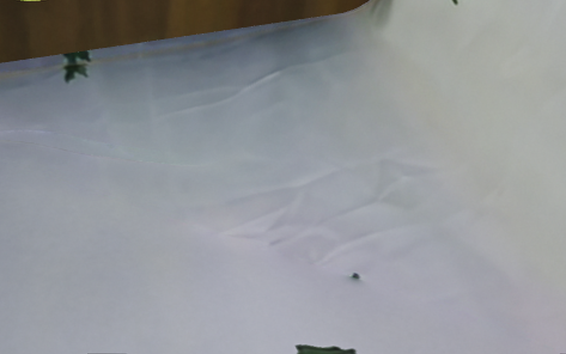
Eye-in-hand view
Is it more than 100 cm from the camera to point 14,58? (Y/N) N
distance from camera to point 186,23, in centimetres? About 72.0 cm from the camera.
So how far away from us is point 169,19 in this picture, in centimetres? 71.0 cm or so.
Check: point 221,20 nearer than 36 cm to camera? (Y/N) N
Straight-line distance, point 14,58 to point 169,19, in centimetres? I'd say 12.0 cm.
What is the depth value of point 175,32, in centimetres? Around 72.3 cm.
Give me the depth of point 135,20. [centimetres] That's 69.6 cm.
